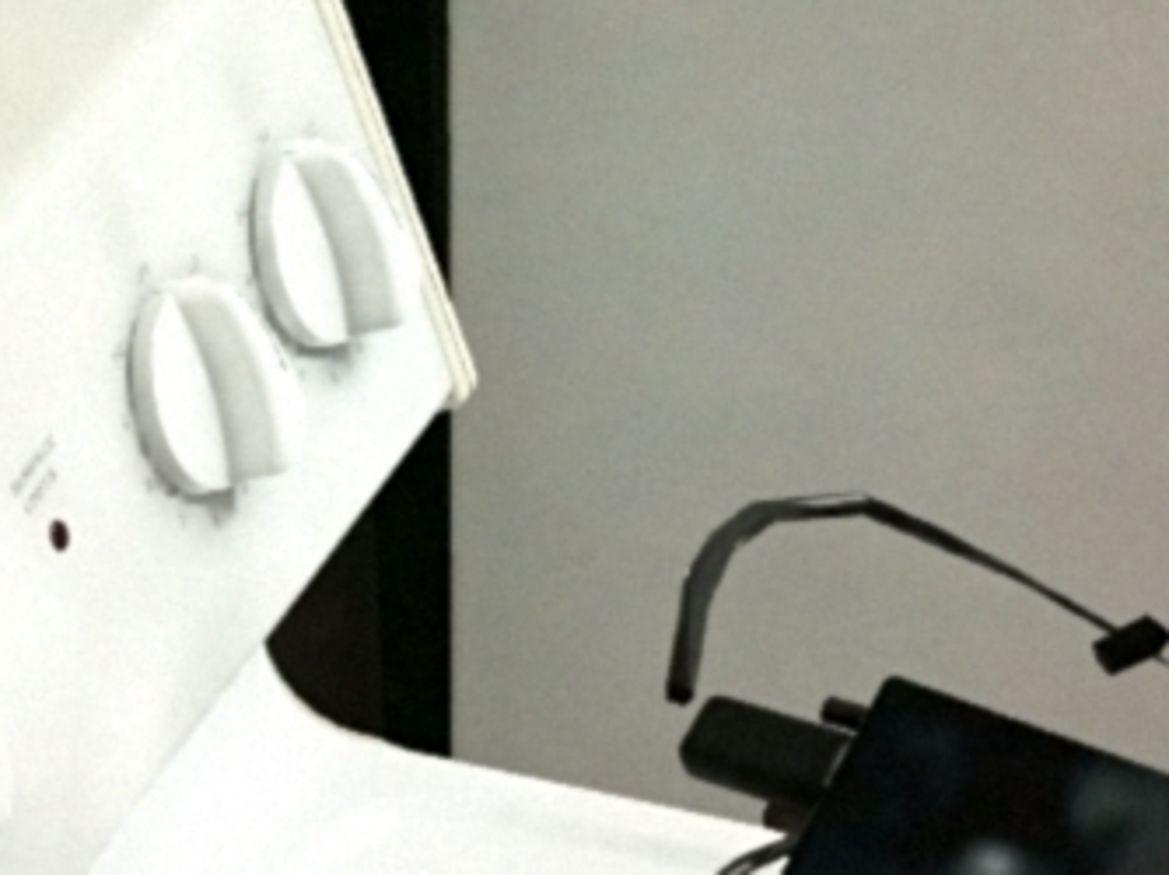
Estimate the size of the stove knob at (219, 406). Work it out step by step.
Real size ≈ 4.9 cm
Edges: (190, 280), (237, 482)
Apparent size = √((237 - 190)² + (482 - 280)²) = 207 px
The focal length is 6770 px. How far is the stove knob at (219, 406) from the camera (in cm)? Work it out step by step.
Distance = focal length × real size / apparent size = 6770 × 4.9 / 207 = 160.3 cm
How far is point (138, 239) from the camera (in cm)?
155.5
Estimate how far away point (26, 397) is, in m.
1.50
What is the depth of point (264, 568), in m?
1.59
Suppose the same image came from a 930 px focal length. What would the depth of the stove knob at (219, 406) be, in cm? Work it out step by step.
Distance = focal length × real size / apparent size = 930 × 4.9 / 207 = 22.0 cm
